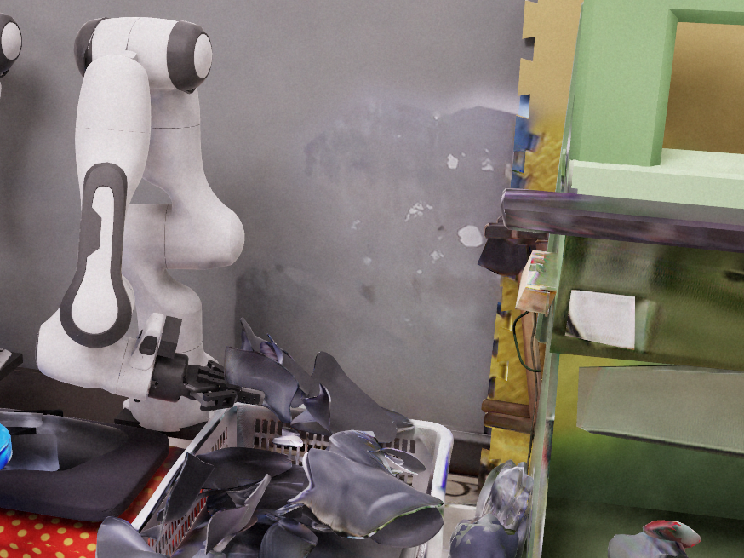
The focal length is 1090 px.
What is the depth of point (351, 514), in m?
1.41
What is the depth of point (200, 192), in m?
1.80
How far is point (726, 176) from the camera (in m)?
1.54
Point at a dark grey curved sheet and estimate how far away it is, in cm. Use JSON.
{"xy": [251, 362], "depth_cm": 166.1}
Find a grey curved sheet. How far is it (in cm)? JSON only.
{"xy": [115, 545], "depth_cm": 147.3}
